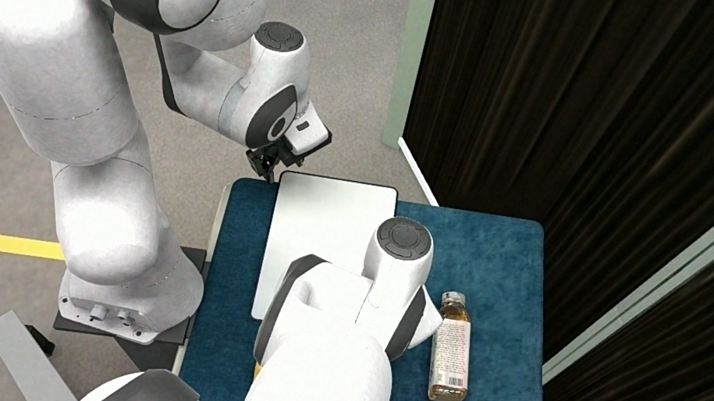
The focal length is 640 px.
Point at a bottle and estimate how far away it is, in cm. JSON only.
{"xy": [449, 345], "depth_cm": 104.1}
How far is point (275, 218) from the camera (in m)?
1.158
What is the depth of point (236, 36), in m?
0.690
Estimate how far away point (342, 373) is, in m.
0.477
